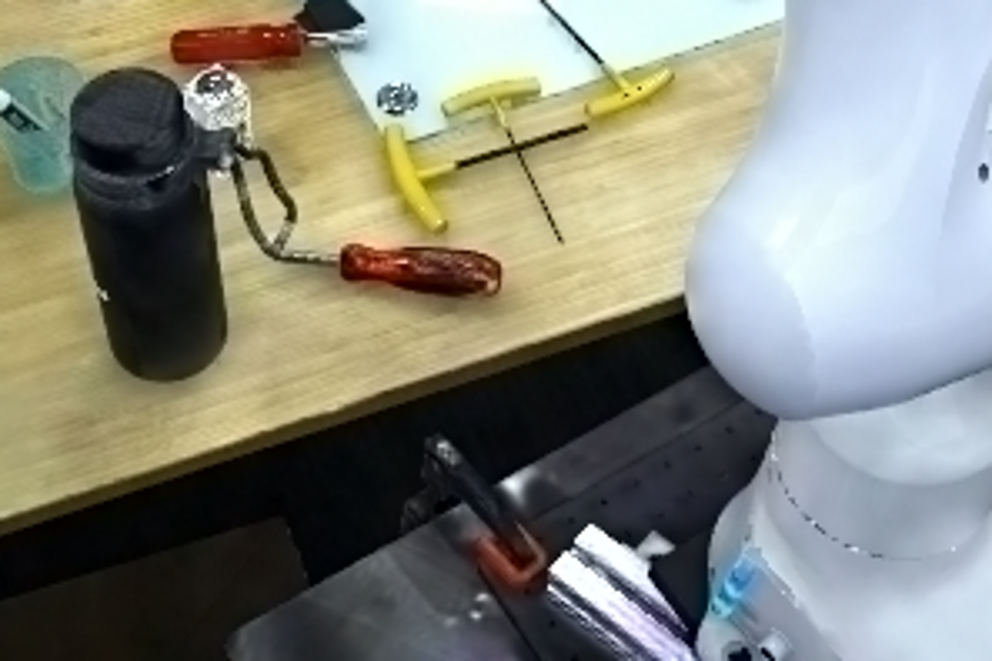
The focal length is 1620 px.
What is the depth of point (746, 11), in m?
1.318
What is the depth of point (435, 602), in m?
1.009
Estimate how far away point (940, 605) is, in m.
0.816
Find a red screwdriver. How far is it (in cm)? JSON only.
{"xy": [462, 285], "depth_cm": 111.5}
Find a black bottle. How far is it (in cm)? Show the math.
Pixel: (175, 335)
Opposite edges: (90, 263), (296, 218)
Span in pixels = √((296 − 90)² + (263 − 218)²) = 211 px
Physical span ≈ 13.1 cm
Depth = focal length × physical span ÷ span in pixels = 1620 × 13.1 ÷ 211 = 100.6 cm
